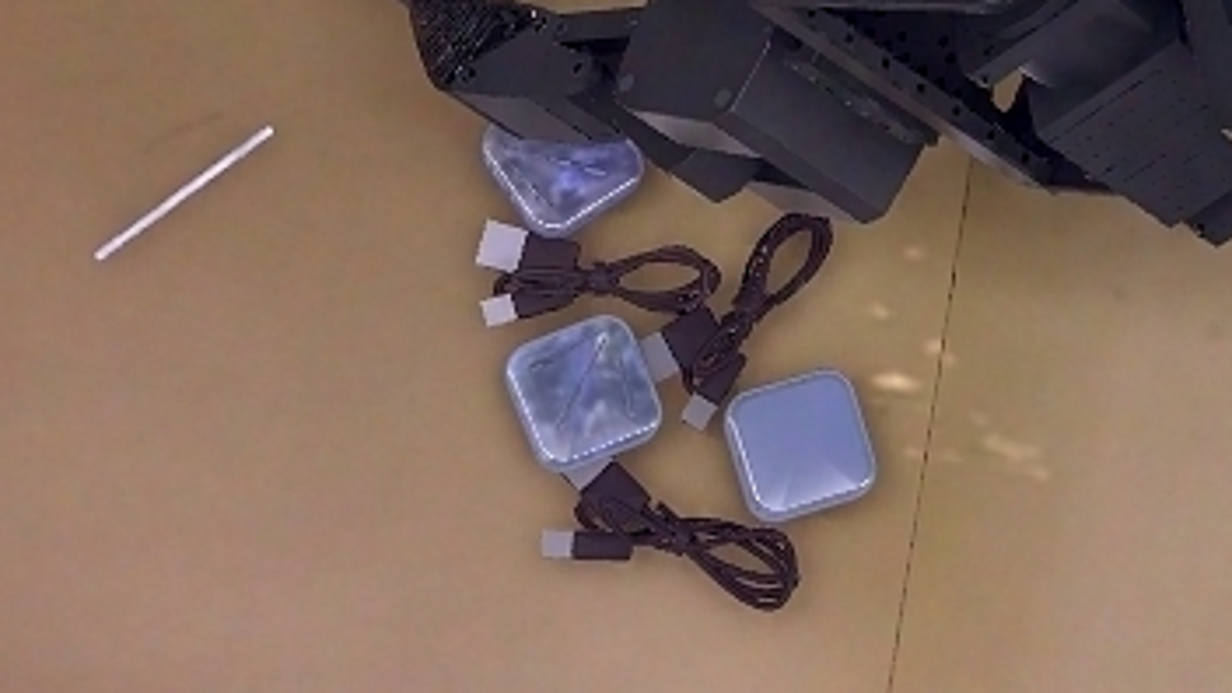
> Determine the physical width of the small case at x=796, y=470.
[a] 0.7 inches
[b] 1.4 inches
b
